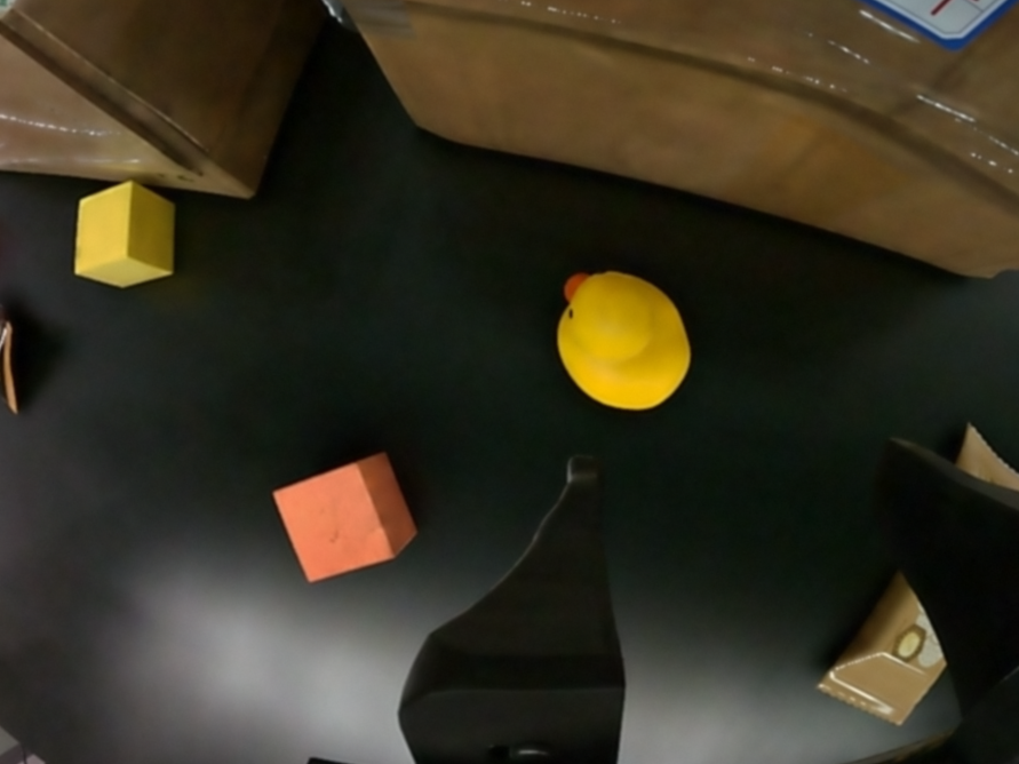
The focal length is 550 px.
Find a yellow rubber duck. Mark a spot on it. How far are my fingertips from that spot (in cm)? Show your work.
Where the fingertips would meet: pixel (749, 483), depth: about 11.9 cm
Yellow rubber duck: pixel (622, 329), depth: about 16.8 cm
Ahead = object depth - fingertip depth = 16.8 - 11.9 = 4.9 cm
Right of the fingertips: about -2.5 cm
Down from the fingertips: about -3.6 cm
Straight-line distance = sqrt(ahead^2 + right^2 + down^2) = sqrt(4.9^2 + (-2.5)^2 + (-3.6)^2) = 6.6 cm
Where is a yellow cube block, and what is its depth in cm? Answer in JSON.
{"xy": [128, 252], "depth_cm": 17.2}
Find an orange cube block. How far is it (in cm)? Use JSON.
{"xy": [367, 531], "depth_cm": 16.6}
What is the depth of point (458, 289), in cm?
21.0
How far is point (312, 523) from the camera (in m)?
0.165
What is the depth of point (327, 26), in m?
0.220
